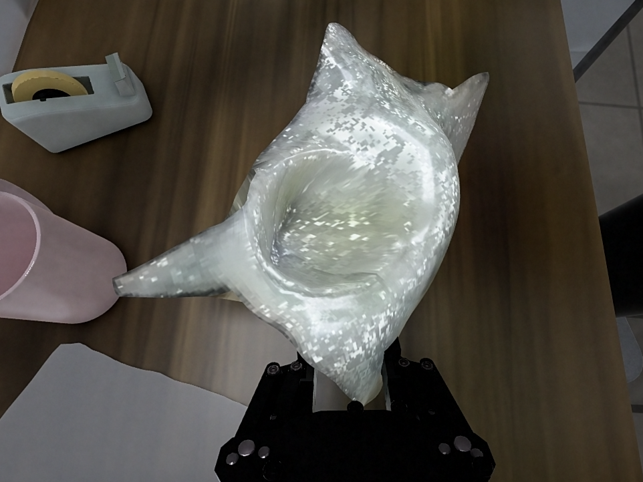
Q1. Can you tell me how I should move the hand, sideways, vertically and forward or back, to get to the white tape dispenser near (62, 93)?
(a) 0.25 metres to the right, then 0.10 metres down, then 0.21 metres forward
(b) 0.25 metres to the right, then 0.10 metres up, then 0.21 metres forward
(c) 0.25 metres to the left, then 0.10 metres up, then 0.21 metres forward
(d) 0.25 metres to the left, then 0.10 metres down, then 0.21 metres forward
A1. c

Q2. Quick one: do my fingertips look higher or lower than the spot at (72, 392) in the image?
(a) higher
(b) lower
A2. a

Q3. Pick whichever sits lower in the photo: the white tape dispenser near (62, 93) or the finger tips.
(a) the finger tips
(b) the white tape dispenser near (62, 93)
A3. a

